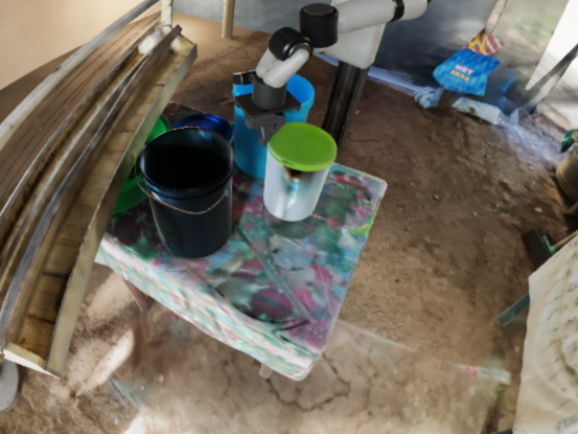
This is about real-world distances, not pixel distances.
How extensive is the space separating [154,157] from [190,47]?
562 mm

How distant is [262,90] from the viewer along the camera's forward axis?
1.647 feet

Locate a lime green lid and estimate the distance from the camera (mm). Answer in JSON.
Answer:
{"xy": [305, 142], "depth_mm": 627}

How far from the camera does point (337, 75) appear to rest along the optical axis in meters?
1.133

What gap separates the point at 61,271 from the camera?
0.450 meters

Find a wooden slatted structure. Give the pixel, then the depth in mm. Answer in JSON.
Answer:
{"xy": [39, 214], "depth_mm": 437}

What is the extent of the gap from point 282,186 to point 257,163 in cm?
15.0

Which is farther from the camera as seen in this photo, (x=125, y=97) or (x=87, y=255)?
(x=125, y=97)

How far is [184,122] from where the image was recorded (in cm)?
89.6

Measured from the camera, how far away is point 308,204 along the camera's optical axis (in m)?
0.690

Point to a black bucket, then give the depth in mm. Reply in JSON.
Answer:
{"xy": [186, 223], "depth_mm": 547}

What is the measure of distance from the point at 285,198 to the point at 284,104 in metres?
0.195

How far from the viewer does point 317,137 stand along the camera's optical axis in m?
0.644

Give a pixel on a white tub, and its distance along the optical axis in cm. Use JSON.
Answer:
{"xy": [300, 199], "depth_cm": 66.3}

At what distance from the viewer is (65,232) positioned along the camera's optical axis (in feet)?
1.623

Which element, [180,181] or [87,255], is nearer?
[87,255]

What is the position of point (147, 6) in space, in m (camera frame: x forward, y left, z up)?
(0.677, 0.369, 0.531)

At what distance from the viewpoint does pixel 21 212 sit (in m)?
0.498

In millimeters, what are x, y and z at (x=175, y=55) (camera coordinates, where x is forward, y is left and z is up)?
(938, 372, 513)

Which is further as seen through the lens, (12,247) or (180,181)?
(180,181)

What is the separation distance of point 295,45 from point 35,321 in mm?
581
